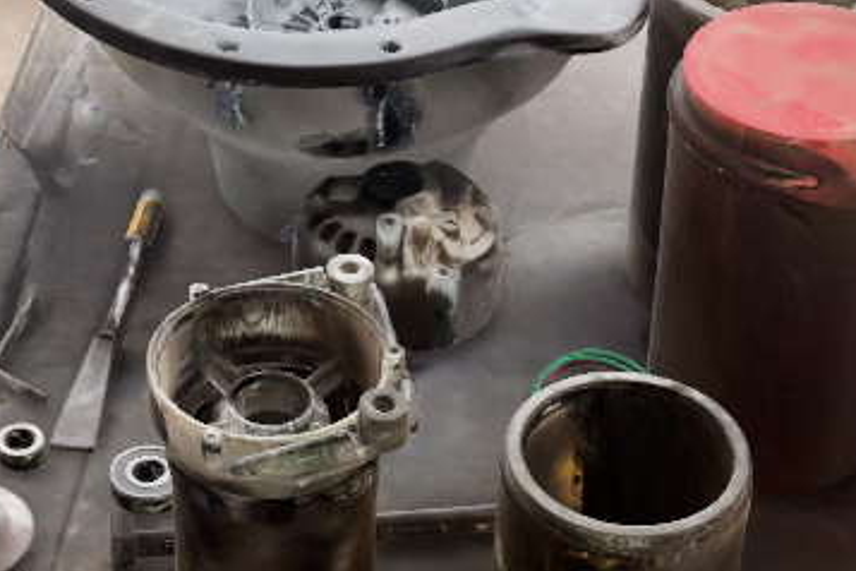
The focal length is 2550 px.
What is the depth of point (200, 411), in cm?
119.9
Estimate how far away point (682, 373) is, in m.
1.33
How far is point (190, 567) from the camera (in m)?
1.20
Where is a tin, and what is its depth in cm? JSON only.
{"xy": [802, 380], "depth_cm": 130.6}
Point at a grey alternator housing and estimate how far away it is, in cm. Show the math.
Pixel: (257, 317)
Opposite edges: (148, 409), (405, 358)
Span in the image = sqrt((405 - 148)^2 + (409 - 358)^2) = 262 px
Actual span: about 11.8 cm
Distance = focal length * actual span / span in the image = 2550 * 11.8 / 262 = 114.8 cm
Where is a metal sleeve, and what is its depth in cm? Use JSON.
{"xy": [605, 541], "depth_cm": 113.2}
